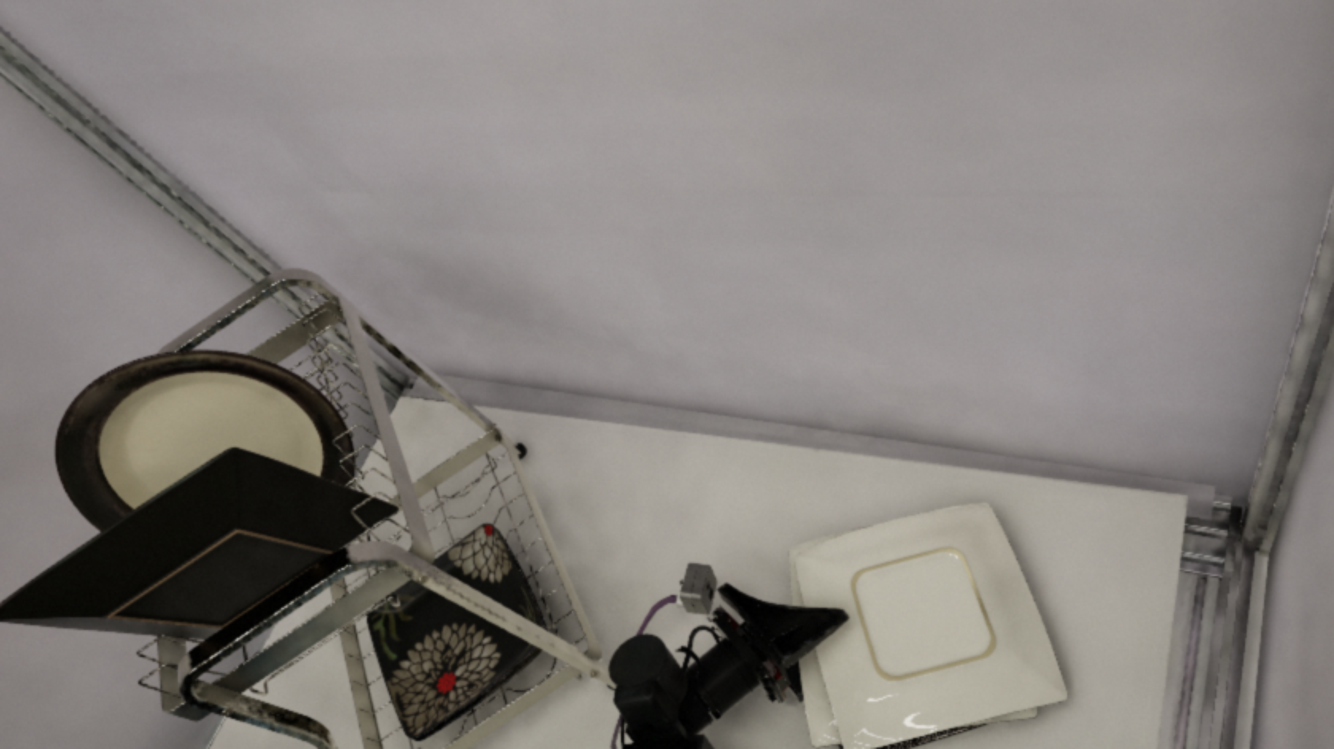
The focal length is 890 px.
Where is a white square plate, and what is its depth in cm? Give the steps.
Pixel: (899, 579)
Opposite edges: (816, 652), (1032, 596)
Size in the image = √((1032 - 816)² + (652 - 596)²) = 223 px
Actual size ≈ 21.6 cm
Depth = focal length × actual size / size in the image = 890 × 21.6 / 223 = 86.2 cm
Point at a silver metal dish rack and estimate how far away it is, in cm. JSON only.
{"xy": [173, 673], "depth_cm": 76.4}
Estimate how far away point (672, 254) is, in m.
0.863
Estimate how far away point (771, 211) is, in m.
0.753
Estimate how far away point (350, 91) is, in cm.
80.7
